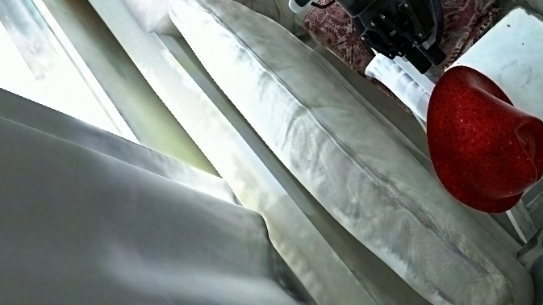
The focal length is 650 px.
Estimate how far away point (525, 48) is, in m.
1.22
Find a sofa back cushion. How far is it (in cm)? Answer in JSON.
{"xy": [392, 221], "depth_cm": 111.1}
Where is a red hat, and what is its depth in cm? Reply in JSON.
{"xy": [478, 155], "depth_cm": 90.3}
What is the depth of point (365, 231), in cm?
113.0
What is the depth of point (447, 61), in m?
1.45
